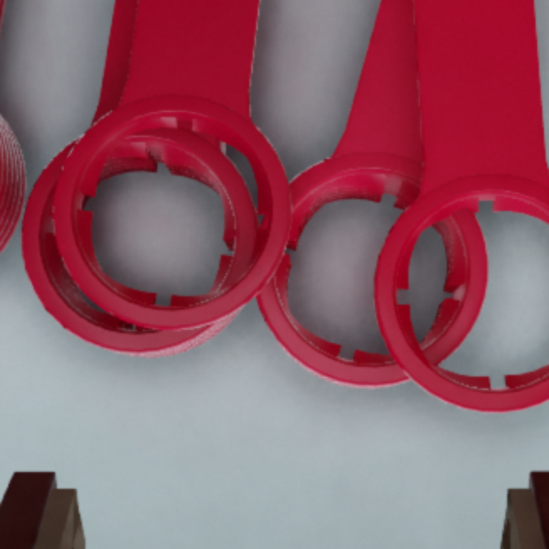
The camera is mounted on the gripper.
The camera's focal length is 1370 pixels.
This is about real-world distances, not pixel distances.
Q: Distance from pixel (385, 71) to pixel (270, 181)?
A: 2.8 centimeters.
Q: Is pixel (466, 47) less than 31 centimeters away from where the picture was taken? (yes/no)
A: Yes.
Q: Pixel (466, 47) to pixel (188, 14), how far?
A: 4.8 centimeters.
